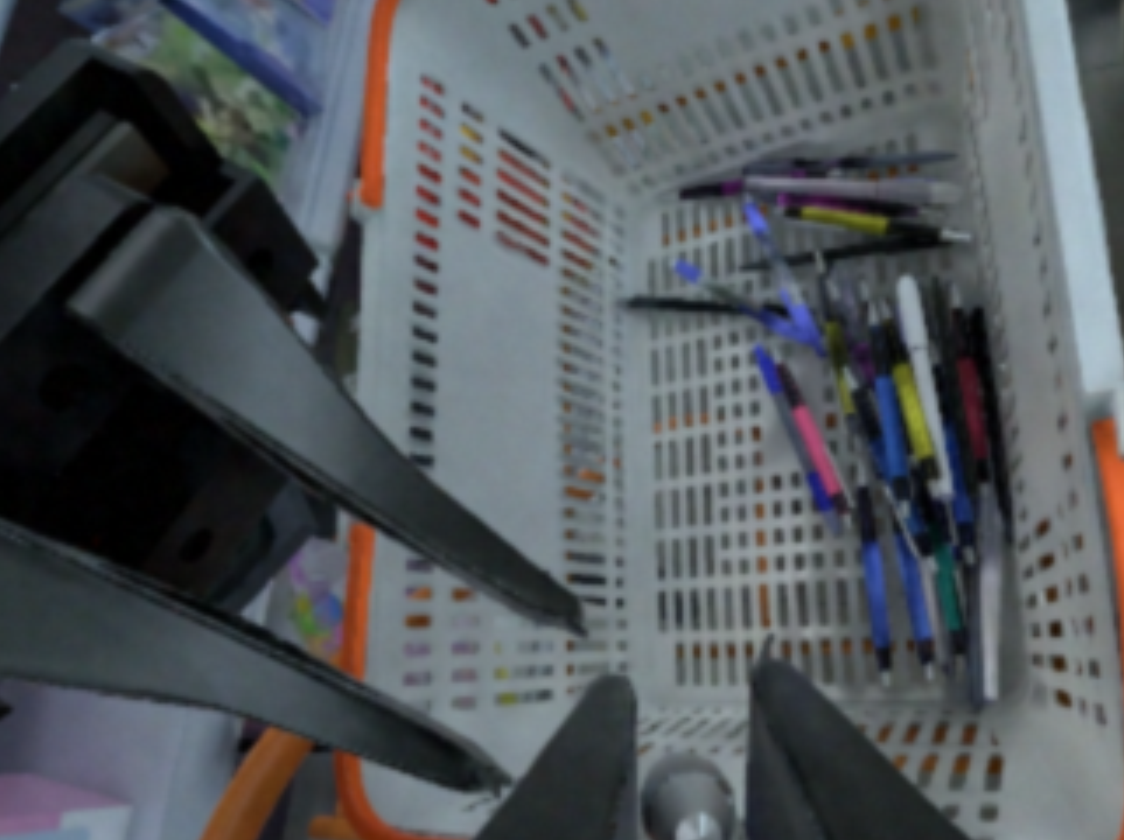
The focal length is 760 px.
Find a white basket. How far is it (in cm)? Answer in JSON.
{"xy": [502, 302], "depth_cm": 48.4}
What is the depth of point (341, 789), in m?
0.355
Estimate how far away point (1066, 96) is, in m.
0.260
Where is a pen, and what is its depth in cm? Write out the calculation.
Position in the image: (835, 204)
Opposite edges: (750, 194), (948, 215)
Size in the image = √((948 − 750)² + (215 − 194)²) = 199 px
Real size ≈ 14.2 cm
Distance = focal length × real size ÷ size in the image = 760 × 14.2 ÷ 199 = 54.2 cm
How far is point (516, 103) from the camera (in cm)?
51.3
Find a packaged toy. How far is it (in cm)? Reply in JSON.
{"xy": [267, 47], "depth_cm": 88.2}
